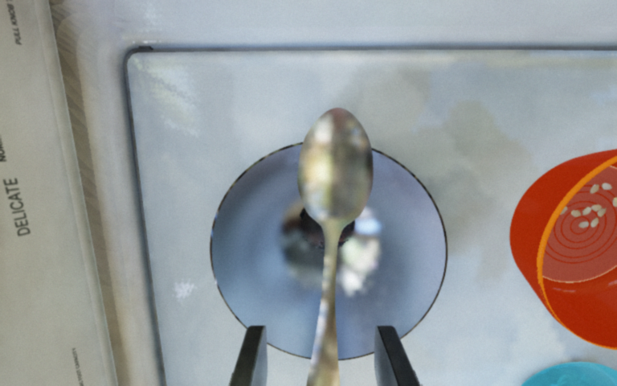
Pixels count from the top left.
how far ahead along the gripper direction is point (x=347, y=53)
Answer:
~4.1 in
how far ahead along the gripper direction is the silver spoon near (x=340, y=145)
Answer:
~1.3 in
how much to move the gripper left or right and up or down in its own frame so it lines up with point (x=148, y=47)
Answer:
left: 4.2 in and up: 5.2 in
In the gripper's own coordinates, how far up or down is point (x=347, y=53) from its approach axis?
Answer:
up: 5.0 in
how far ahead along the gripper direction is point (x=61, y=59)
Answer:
~3.9 in
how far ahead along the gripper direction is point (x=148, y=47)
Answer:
~4.3 in
